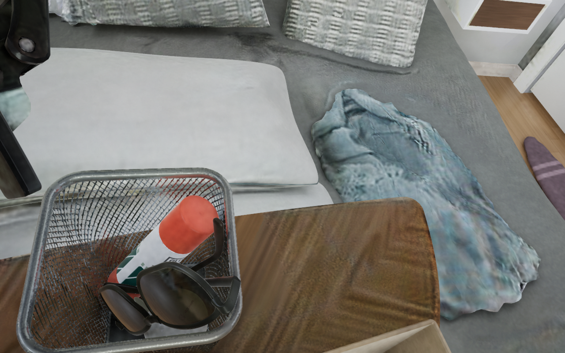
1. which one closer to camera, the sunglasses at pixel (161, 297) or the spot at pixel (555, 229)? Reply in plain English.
the sunglasses at pixel (161, 297)
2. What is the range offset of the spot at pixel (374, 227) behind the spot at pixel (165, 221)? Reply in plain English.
About 126mm.
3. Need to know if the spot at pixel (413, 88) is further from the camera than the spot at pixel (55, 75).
yes
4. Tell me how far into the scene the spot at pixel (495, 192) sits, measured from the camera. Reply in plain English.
The spot at pixel (495, 192) sits about 1088mm away.
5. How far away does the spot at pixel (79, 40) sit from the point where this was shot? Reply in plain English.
1112mm.
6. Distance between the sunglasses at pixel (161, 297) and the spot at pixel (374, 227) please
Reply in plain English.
Best guess: 220mm.
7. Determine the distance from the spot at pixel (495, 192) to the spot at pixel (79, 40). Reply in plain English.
About 1200mm, straight-line.
